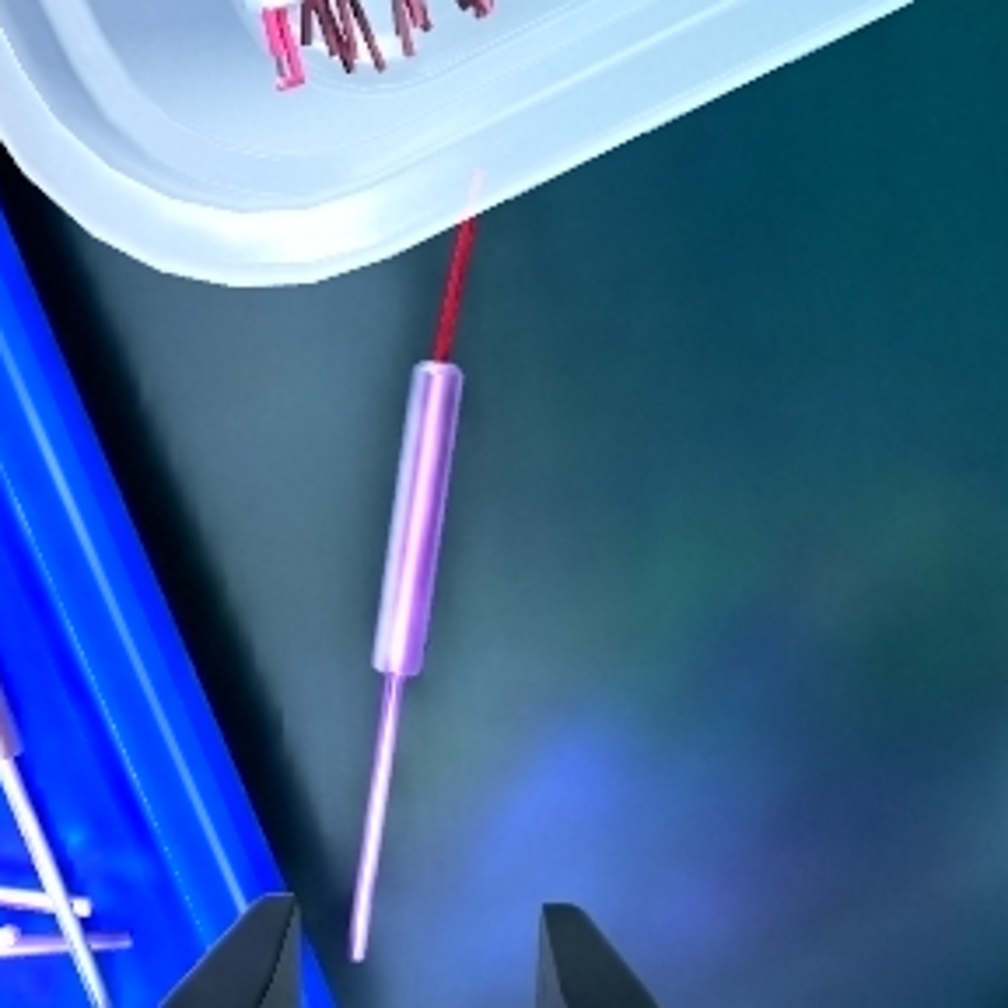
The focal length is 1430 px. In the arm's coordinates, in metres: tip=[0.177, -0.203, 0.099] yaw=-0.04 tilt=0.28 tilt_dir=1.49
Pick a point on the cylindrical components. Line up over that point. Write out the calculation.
Cylindrical components: pixel (260, 8)
Where the gripper would land: (419, 736)
Error right in the picture ≈ -0.015 m
Error up in the picture ≈ 0.078 m
Picture right, in the arm's axes = (cos(yaw), sin(yaw)) = (cos(-0.04), sin(-0.04)) = (0.999, -0.040)
Picture up, in the arm's axes = (-sin(yaw), cos(yaw)) = (0.040, 0.999)
Move = error right × picture right + error up × picture up = -0.015 × (0.999, -0.040) + 0.078 × (0.040, 0.999) = (-0.012, 0.079) m
New position = tip + move = (0.177, -0.203) + (-0.012, 0.079) = (0.165, -0.124) m
Length of the move = √((-0.012)² + 0.079²) = 0.080 m
Lined up to begin with (within 0.02 m)? 0.080 ≥ 0.02, so no
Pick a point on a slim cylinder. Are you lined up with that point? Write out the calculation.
Slim cylinder: pixel (418, 432)
Where the gripper would land: (419, 736)
Error right in the picture ≈ -0.001 m
Error up in the picture ≈ 0.038 m
Picture right, in the arm's axes = (cos(yaw), sin(yaw)) = (cos(-0.04), sin(-0.04)) = (0.999, -0.040)
Picture up, in the arm's axes = (-sin(yaw), cos(yaw)) = (0.040, 0.999)
Move = error right × picture right + error up × picture up = -0.001 × (0.999, -0.040) + 0.038 × (0.040, 0.999) = (0.001, 0.038) m
New position = tip + move = (0.177, -0.203) + (0.001, 0.038) = (0.178, -0.165) m
Length of the move = √(0.001² + 0.038²) = 0.038 m
Lined up (within 0.02 m)? 0.038 ≥ 0.02, so no
